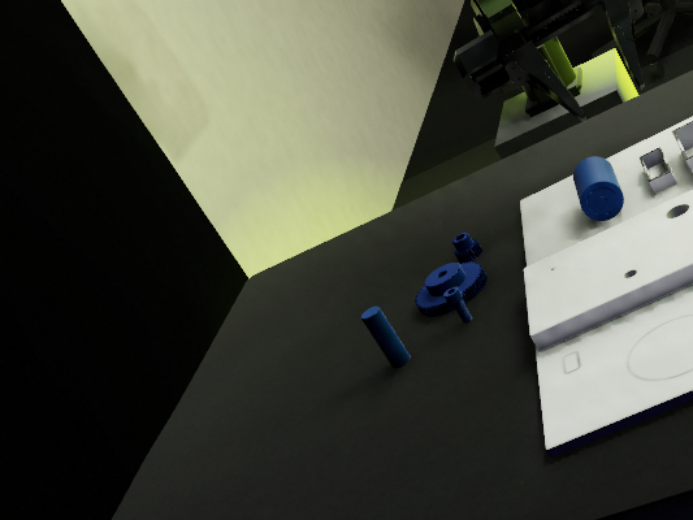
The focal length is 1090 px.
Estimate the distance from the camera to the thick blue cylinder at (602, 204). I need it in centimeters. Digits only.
84.1
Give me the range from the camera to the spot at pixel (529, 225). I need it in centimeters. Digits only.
91.9
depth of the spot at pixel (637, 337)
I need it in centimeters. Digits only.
68.2
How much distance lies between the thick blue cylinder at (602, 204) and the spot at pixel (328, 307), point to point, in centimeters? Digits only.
29.7
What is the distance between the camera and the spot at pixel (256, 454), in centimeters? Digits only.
84.7
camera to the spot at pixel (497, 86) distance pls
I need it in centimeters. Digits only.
93.5
